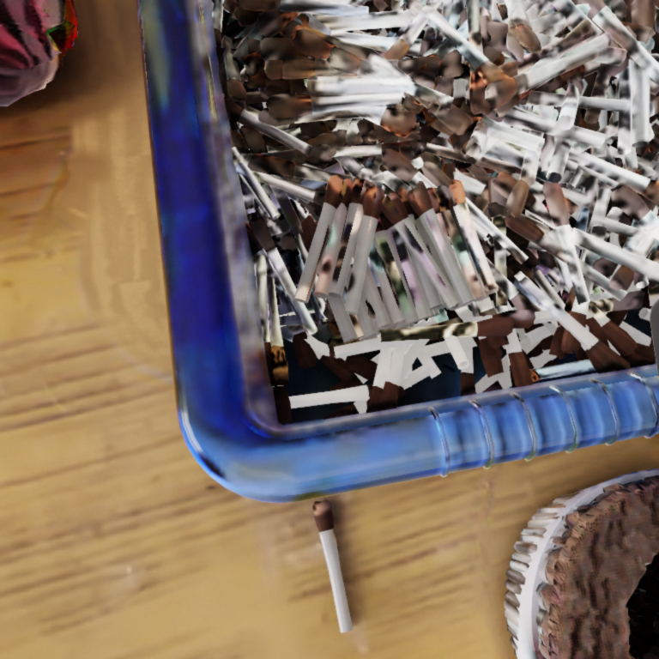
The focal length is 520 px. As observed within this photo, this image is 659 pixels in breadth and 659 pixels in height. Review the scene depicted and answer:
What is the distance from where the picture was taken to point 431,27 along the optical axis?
0.157m

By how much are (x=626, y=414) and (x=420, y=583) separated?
0.086m

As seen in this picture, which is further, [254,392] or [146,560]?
[146,560]

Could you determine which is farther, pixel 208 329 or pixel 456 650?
pixel 456 650

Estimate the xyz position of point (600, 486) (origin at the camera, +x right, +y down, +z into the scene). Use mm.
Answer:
(72, 42, 139)

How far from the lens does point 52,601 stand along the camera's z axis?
0.145 metres

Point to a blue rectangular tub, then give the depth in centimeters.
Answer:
(208, 418), 9.3 centimeters

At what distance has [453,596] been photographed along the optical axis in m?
0.154

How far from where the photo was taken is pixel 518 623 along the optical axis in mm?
141

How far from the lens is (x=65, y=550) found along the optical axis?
14.9 cm

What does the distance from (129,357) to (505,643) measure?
0.470 feet

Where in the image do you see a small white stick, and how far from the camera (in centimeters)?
[328,543], 15.2 centimeters

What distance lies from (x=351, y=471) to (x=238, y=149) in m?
0.109

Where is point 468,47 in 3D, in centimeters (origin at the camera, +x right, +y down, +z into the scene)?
(3.7, -7.5, 13.8)

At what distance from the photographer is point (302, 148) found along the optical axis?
15.5 cm

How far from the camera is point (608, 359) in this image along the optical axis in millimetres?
140

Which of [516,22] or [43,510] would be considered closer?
[516,22]

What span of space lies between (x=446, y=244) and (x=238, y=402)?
7.4 centimetres

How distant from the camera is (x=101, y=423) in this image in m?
0.160
